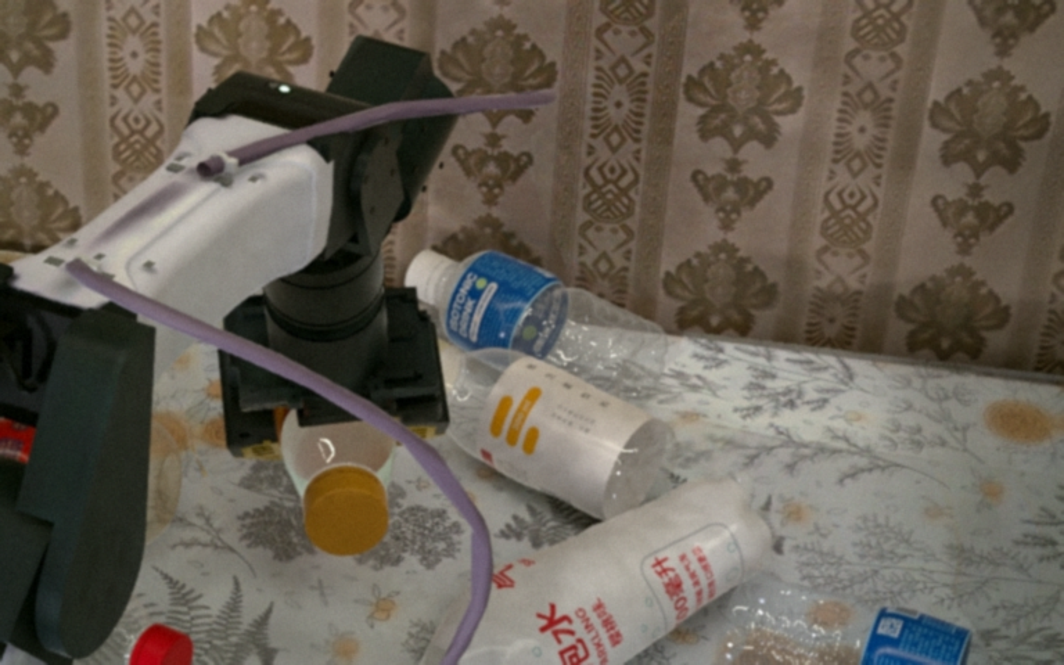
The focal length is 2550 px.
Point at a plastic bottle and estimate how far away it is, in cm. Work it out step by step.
Location: (583, 446)
Edge pixels: (521, 483), (574, 377)
Span in the image = √((574 - 521)² + (483 - 377)²) = 119 px
Real span ≈ 6.5 cm
Depth = focal length × real span / span in the image = 2550 × 6.5 / 119 = 139.3 cm
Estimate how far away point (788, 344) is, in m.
1.54
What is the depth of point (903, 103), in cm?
145.5
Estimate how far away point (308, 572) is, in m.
1.36
